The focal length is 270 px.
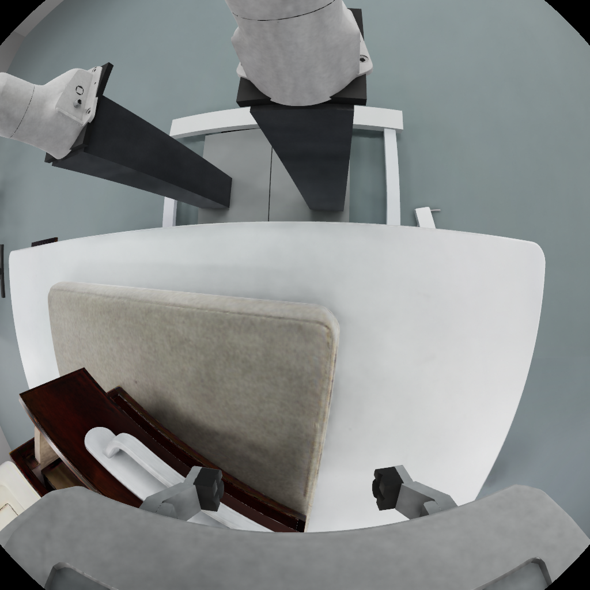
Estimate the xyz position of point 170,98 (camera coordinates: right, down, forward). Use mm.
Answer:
(-728, -1150, 1144)

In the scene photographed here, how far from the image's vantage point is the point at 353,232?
0.989 ft

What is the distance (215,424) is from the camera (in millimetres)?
307

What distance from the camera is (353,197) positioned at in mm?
1087

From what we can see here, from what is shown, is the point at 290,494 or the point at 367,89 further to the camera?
the point at 367,89

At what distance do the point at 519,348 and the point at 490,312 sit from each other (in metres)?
0.086

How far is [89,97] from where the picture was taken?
1.036 ft

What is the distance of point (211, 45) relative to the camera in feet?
3.467

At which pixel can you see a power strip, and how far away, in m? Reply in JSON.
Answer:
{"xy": [423, 216], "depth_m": 1.021}

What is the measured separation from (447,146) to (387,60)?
56.9 centimetres

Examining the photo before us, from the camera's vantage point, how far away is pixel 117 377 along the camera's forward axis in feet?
1.071

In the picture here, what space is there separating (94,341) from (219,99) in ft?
4.450

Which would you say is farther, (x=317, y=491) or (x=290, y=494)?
(x=317, y=491)

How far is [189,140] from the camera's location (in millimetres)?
1164

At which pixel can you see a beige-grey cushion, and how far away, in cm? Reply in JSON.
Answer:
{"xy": [219, 385], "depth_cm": 29.6}

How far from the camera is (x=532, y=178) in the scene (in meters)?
0.902

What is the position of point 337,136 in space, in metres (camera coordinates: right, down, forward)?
(0.068, -0.250, 0.367)

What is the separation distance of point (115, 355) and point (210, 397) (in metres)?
0.163

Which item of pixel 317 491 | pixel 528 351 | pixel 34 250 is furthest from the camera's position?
pixel 34 250
